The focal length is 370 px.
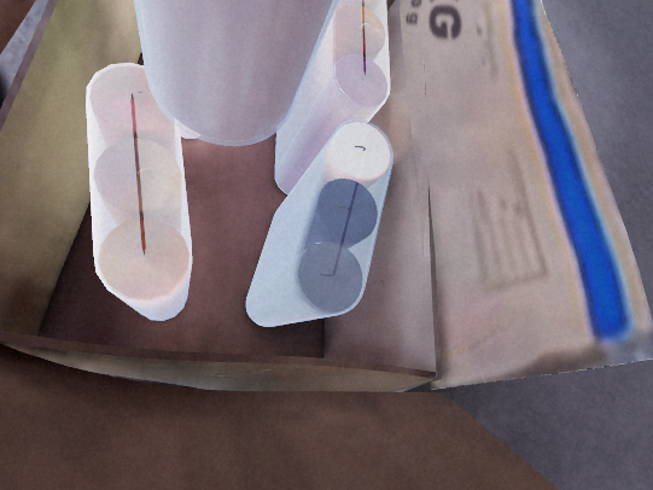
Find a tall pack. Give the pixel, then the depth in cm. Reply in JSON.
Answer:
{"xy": [307, 237], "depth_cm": 24.1}

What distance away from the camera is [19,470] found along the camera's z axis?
4.26 inches

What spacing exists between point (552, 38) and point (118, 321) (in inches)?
16.37

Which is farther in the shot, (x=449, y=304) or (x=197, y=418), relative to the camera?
(x=449, y=304)

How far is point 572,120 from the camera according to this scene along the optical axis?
8.28 inches

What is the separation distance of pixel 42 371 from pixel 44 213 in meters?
0.15

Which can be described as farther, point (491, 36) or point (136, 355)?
point (491, 36)

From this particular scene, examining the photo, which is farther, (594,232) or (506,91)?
(506,91)

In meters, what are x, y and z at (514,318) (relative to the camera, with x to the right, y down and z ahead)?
(0.102, 0.040, 0.208)

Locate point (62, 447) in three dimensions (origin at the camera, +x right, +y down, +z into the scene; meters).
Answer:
(-0.088, 0.067, 0.120)

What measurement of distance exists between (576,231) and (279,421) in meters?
0.17

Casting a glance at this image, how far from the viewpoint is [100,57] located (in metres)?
0.29

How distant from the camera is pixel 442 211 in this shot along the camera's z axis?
0.25 metres

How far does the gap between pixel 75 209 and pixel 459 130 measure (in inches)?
12.85

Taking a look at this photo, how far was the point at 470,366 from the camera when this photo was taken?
0.720 ft

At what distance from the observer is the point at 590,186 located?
196 millimetres

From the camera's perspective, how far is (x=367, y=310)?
334mm

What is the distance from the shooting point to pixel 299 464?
5.67 inches
